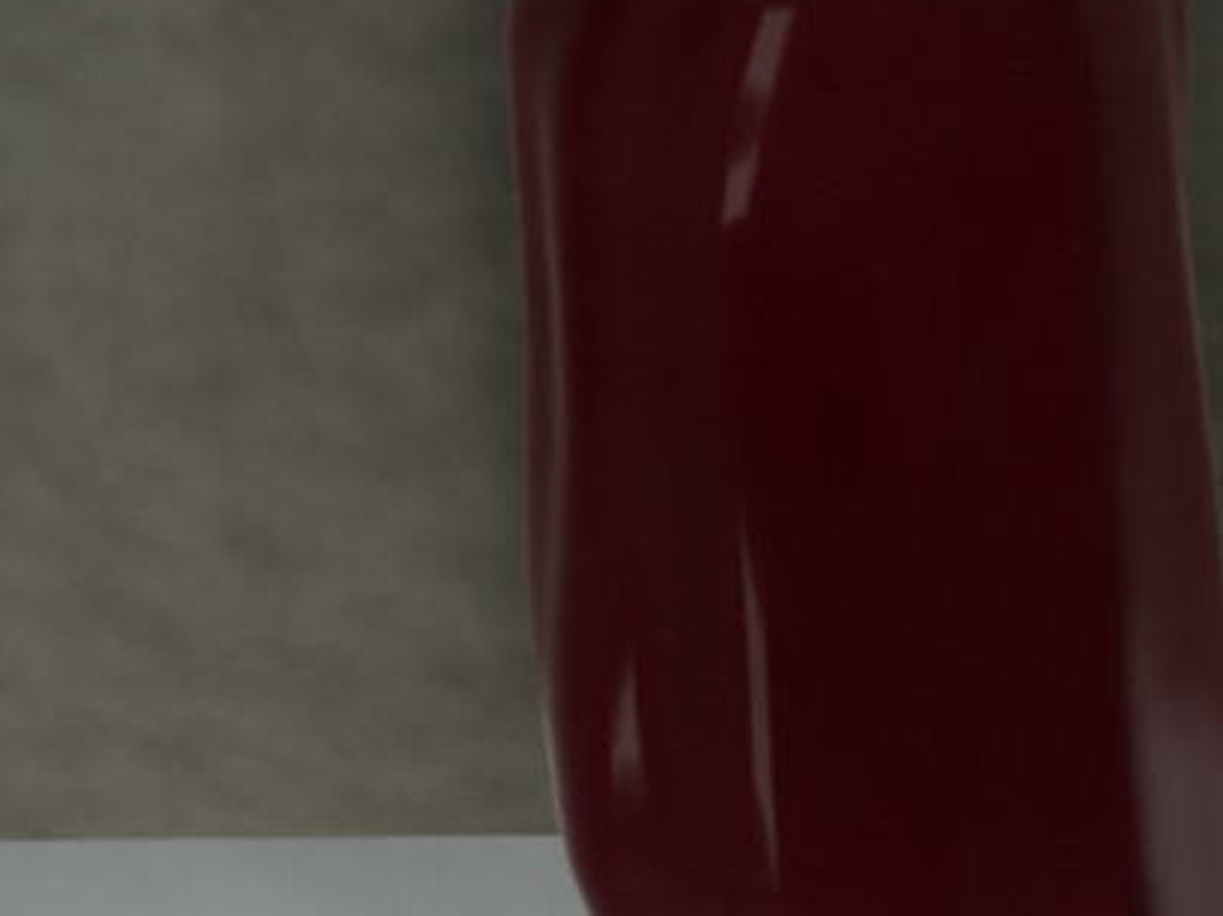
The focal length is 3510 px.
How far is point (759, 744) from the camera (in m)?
0.19
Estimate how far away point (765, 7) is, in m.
0.17
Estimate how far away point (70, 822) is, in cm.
25.4
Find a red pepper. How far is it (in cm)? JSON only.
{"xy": [881, 353], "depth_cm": 18.0}
